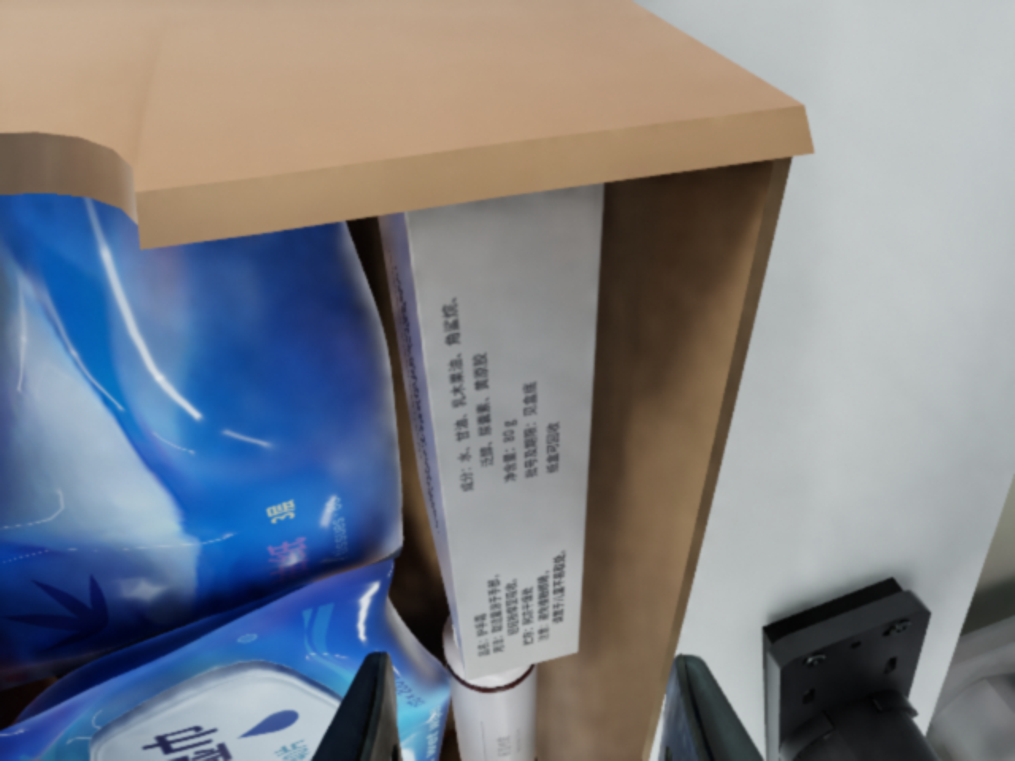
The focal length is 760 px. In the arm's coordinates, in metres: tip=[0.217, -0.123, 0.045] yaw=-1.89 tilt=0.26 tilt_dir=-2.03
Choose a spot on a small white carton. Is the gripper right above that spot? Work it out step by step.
Small white carton: at (519, 569)
Going straight down, the gripper lands at: (482, 534)
Error right in the image: about 0.007 m
Error up in the image: about -0.014 m
Image right, in the arm's axes = (cos(yaw), sin(yaw)) = (cos(-1.89), sin(-1.89)) = (-0.314, -0.949)
Image up, in the arm's axes = (-sin(yaw), cos(yaw)) = (0.949, -0.314)
Move = error right * image right + error up * image up = 0.007 * (-0.314, -0.949) + (-0.014) * (0.949, -0.314) = (-0.015, -0.002) m
New position = tip + move = (0.217, -0.123) + (-0.015, -0.002) = (0.202, -0.125) m
Length of the move = sqrt((-0.015)^2 + (-0.002)^2) = 0.015 m
Lined up (within 0.02 m)? 0.015 < 0.02, so yes
